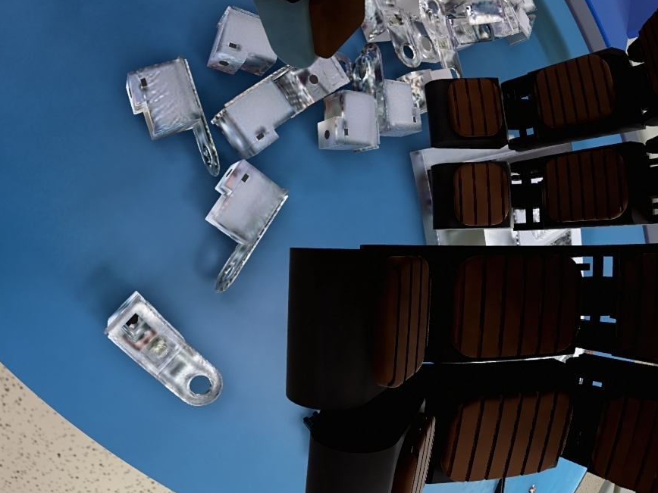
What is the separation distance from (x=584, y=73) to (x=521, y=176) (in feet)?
0.123

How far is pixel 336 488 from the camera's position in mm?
40

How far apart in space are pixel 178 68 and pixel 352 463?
0.434 feet

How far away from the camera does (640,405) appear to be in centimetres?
5.0

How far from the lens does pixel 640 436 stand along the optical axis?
0.157 feet

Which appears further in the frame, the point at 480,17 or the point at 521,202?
the point at 480,17

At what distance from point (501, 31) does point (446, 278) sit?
0.243 metres

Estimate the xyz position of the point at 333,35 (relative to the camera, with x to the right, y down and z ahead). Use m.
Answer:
(0.002, -0.046, 0.077)

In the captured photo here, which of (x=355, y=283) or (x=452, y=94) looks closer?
(x=355, y=283)

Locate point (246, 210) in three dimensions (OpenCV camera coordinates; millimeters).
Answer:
(-30, -13, 138)

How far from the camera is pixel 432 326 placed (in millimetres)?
67

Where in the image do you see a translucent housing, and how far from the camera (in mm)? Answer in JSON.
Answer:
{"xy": [242, 185], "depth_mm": 137}

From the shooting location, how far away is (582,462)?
0.062 meters

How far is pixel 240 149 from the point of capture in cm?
14.6

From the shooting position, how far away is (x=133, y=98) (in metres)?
0.118

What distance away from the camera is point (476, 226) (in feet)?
0.354

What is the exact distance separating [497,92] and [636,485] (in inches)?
4.11
